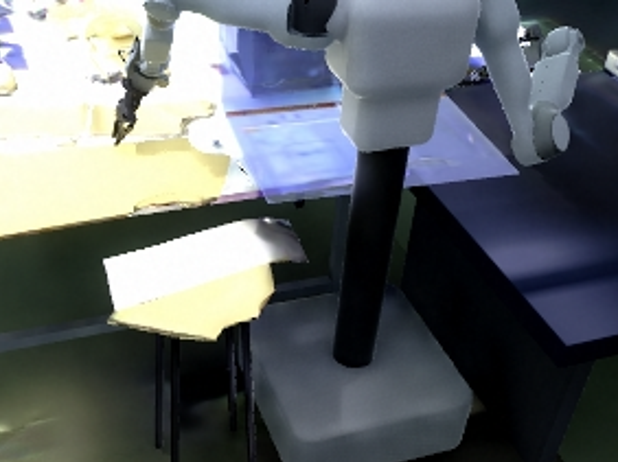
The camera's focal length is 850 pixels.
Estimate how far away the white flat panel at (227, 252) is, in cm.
229.8
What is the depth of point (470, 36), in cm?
189.5
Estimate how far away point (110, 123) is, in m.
2.562
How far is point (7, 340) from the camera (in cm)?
262.8
